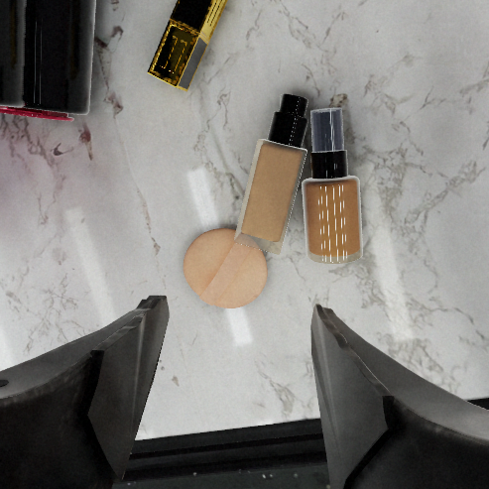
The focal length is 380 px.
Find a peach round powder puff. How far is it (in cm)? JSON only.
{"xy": [230, 284], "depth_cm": 27.4}
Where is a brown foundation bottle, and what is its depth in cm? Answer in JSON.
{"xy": [334, 245], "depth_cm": 23.1}
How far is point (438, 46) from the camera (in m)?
0.241
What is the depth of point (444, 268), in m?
0.259
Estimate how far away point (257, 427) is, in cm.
31.0
